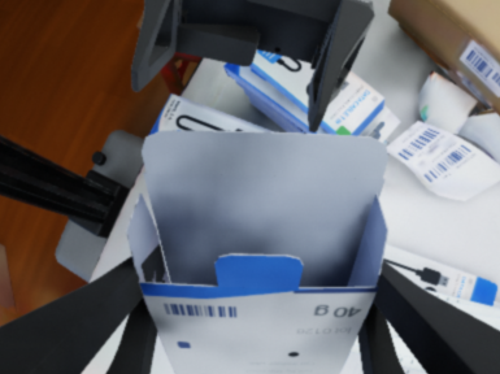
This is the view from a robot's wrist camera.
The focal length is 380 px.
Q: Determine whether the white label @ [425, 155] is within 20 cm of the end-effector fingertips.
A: no
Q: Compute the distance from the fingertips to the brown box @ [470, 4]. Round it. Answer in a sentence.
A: The gap between the jaw tips and the brown box @ [470, 4] is about 37 cm.
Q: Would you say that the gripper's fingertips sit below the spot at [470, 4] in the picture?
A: Yes.
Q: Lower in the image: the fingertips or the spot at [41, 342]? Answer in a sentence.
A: The spot at [41, 342] is lower in the image.
